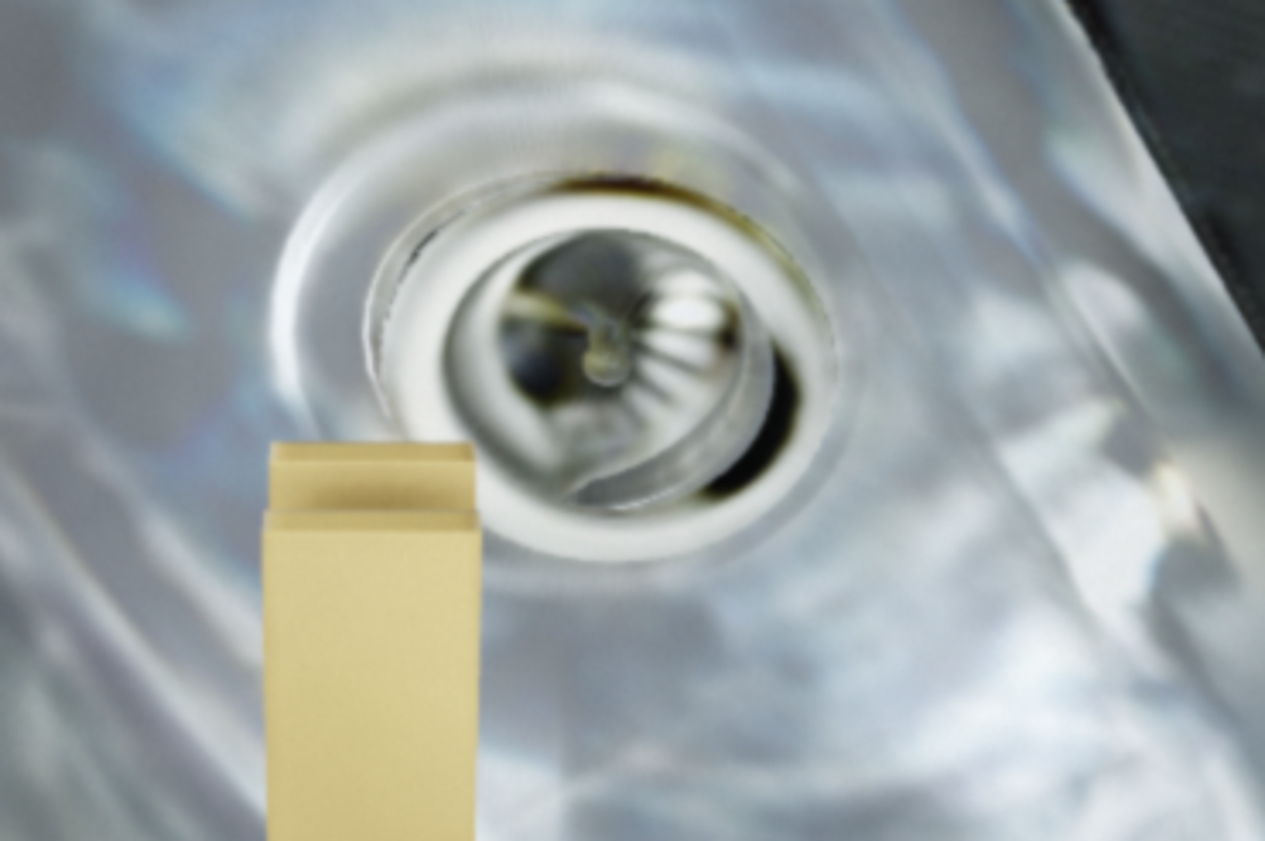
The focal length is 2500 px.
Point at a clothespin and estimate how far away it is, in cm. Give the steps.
Position in the image: (343, 617)
Edge pixels: (267, 810), (474, 810)
Apparent span = 474 - 267 = 207 px
Actual span ≈ 1.0 cm
Distance from the camera = focal length × actual span / apparent span = 2500 × 1.0 / 207 = 12.1 cm
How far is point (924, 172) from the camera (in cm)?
56.3
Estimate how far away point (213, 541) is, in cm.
65.0
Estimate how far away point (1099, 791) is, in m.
0.66
